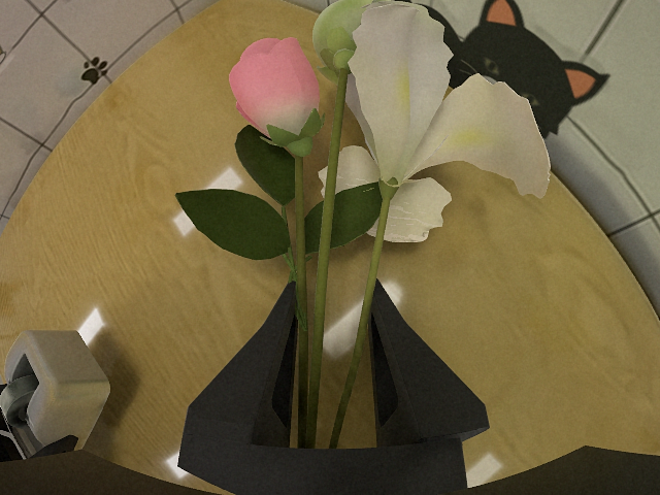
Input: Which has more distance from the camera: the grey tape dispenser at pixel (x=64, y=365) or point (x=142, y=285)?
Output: Point (x=142, y=285).
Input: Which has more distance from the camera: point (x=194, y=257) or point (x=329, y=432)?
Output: Point (x=194, y=257).
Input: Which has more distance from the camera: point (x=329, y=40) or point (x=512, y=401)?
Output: Point (x=512, y=401).
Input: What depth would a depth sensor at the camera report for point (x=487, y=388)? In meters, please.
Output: Roughly 0.147 m.
